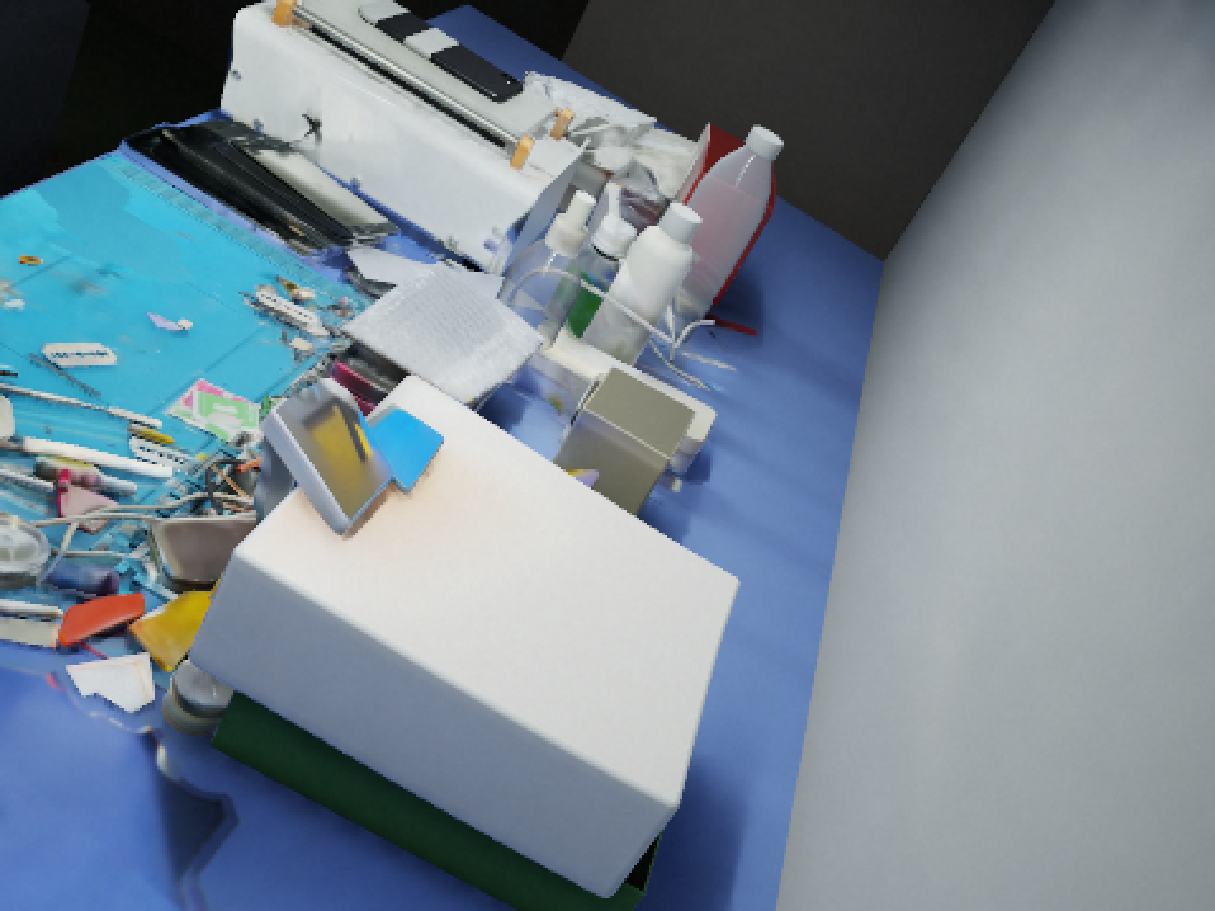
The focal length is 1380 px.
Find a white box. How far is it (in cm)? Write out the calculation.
Position in the image: (435, 655)
Edge pixels: (277, 505), (692, 746)
Apparent size = √((692 − 277)² + (746 − 505)²) = 480 px
Physical size ≈ 22.0 cm
Distance = focal length × physical size ÷ apparent size = 1380 × 22.0 ÷ 480 = 63.2 cm
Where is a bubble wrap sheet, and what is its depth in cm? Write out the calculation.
Position in the image: (435, 321)
Edge pixels: (387, 294), (510, 378)
Apparent size = √((510 − 387)² + (378 − 294)²) = 149 px
Physical size ≈ 9.8 cm
Distance = focal length × physical size ÷ apparent size = 1380 × 9.8 ÷ 149 = 90.8 cm
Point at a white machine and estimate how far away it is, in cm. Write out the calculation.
Position in the image: (490, 176)
Edge pixels: (233, 30), (554, 208)
Apparent size = √((554 − 233)² + (208 − 30)²) = 367 px
Physical size ≈ 29.1 cm
Distance = focal length × physical size ÷ apparent size = 1380 × 29.1 ÷ 367 = 109.4 cm
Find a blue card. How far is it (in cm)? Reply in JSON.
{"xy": [402, 445], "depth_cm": 70.1}
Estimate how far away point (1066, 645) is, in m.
0.595
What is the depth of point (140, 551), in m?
0.721
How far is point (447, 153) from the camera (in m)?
1.135
